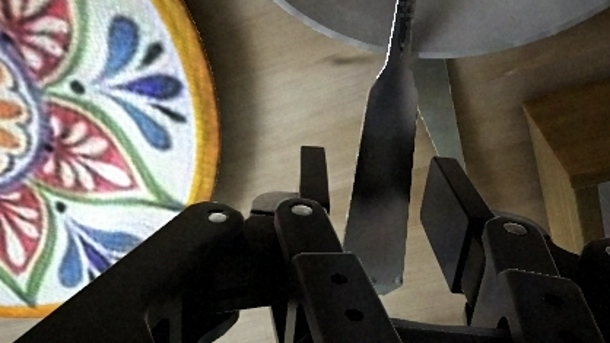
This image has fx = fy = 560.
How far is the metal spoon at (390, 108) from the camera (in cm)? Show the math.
Physical size ~ 1.6 cm
Endpoints: (364, 106), (417, 110)
Size in pixels = sqrt((417 - 364)**2 + (110 - 106)**2) = 53 px
Depth = focal length * physical size / size in pixels = 560 * 1.6 / 53 = 16.9 cm
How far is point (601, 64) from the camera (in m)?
0.22
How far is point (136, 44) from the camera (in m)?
0.22
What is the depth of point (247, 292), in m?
0.12
